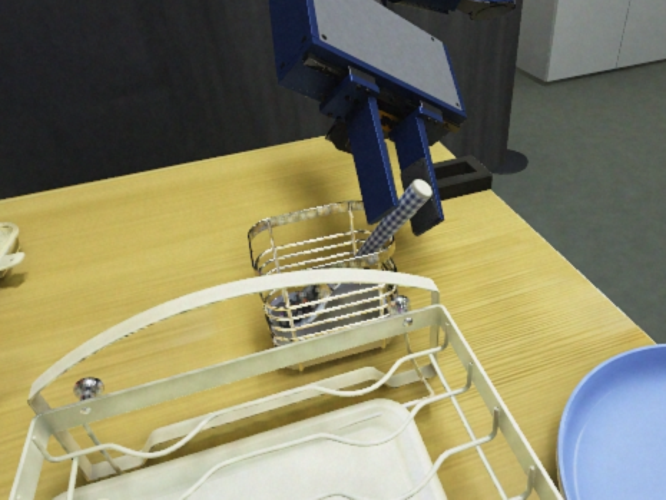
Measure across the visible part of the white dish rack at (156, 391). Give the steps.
True size ≈ 25.3 cm
Edges: (33, 383), (491, 383)
Size in the image = 491 - 33 = 458 px
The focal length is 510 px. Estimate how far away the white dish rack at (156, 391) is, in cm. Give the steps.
Distance = focal length · true size / size in the image = 510 · 25.3 / 458 = 28.2 cm
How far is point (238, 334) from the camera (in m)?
0.445
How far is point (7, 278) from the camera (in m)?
0.530
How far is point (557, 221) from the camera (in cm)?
182.9
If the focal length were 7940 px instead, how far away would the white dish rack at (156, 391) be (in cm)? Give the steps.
Distance = focal length · true size / size in the image = 7940 · 25.3 / 458 = 438.6 cm
